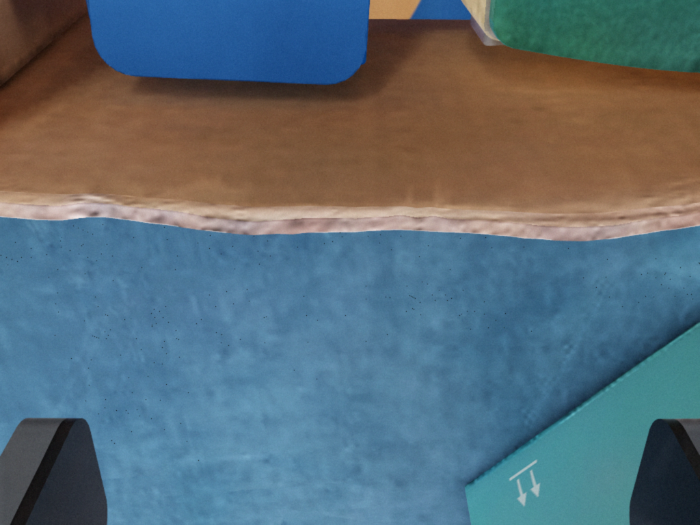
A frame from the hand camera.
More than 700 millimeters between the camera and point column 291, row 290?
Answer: no
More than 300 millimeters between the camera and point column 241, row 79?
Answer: no
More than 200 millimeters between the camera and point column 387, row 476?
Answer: yes
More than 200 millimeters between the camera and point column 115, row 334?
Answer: yes
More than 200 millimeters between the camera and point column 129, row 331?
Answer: yes
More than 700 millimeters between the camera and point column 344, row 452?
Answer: no
